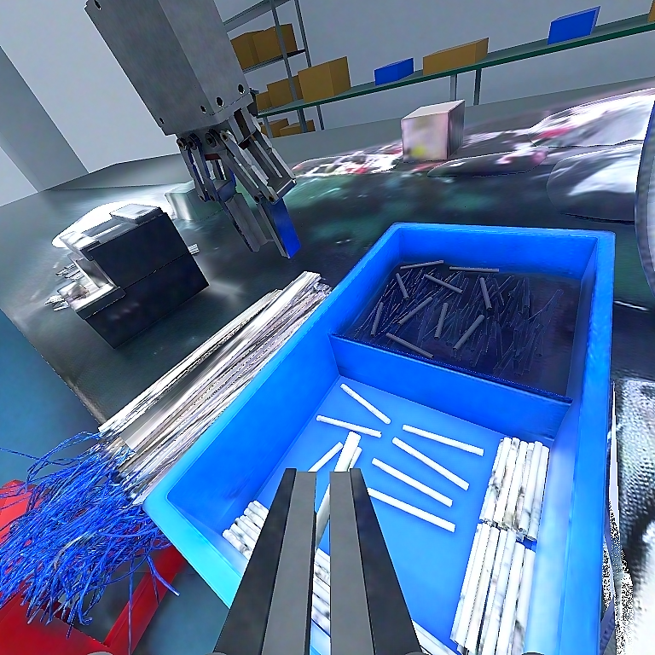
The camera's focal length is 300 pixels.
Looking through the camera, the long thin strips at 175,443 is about 0.249 metres away.
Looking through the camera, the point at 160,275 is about 0.494 metres away.
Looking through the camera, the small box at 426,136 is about 0.776 metres away.
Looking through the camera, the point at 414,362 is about 0.239 metres away.
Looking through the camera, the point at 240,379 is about 0.287 metres away.
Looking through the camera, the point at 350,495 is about 0.097 metres away.
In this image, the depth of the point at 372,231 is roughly 0.575 metres.
